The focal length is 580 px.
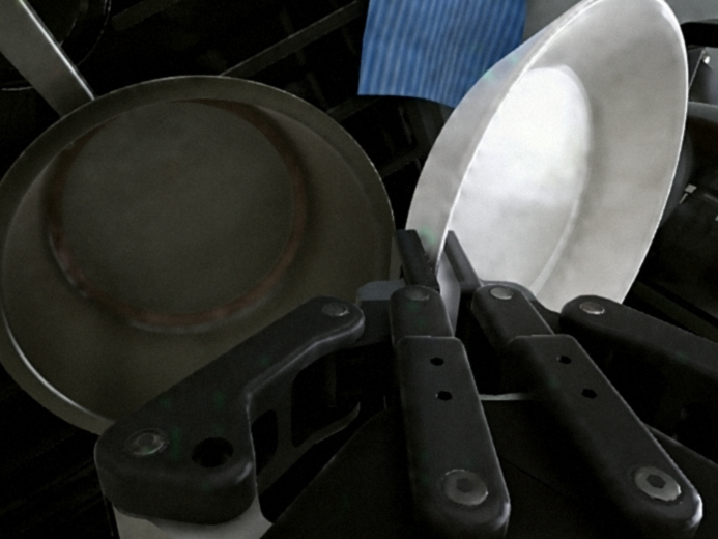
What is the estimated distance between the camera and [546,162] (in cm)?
22.4

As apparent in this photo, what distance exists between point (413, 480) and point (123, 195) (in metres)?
0.304

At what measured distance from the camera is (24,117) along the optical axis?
1.183ft

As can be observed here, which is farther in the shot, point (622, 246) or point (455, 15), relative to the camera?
point (455, 15)

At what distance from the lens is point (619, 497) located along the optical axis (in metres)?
0.074

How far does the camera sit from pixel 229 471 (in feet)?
0.262

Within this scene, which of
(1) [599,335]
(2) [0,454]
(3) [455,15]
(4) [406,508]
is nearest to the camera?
(4) [406,508]

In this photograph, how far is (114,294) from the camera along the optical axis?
0.359m

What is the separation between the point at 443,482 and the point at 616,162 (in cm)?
21.3

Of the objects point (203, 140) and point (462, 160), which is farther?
point (203, 140)

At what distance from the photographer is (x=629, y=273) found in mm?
261

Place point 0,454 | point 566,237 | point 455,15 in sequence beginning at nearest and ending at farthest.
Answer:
point 566,237, point 455,15, point 0,454

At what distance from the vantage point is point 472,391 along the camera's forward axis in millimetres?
91

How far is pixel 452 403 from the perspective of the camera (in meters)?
0.088

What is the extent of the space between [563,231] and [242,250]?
206 millimetres

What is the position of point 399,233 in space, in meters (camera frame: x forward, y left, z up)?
(0.163, -0.011, 0.010)

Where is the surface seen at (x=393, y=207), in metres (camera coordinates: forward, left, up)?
(0.475, -0.028, 0.050)

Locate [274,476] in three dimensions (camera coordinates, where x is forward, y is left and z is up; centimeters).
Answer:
(11.1, 1.6, -4.0)

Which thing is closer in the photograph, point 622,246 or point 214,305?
point 622,246

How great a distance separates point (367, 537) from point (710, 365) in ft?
0.240

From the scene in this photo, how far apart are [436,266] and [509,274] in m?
0.093

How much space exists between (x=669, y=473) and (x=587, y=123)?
0.610 feet

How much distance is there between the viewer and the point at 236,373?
99mm
